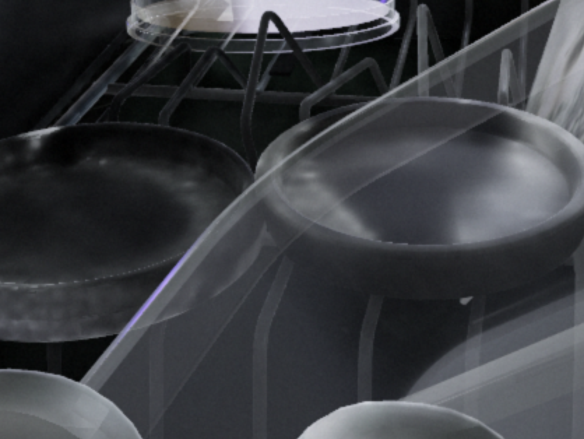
If I'm looking through this camera, how far away is the round disc at (245, 2)? Answer in centimeters. Return JSON.
Answer:
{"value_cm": 49.6}
depth of the spot at (85, 81)
Answer in centimeters. Return JSON.
Answer:
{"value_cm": 44.3}
Tell me how far into the scene the spot at (37, 38) sits, measured from the camera. Answer in centimeters. Return JSON.
Answer:
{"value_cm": 41.1}
What's the distance to the spot at (192, 213) from the camera position? Answer in centimeters. Return JSON.
Answer:
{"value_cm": 31.3}
Compute the depth of the spot at (0, 355) in camera coordinates. Answer in centimeters. Return JSON.
Answer:
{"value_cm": 40.6}
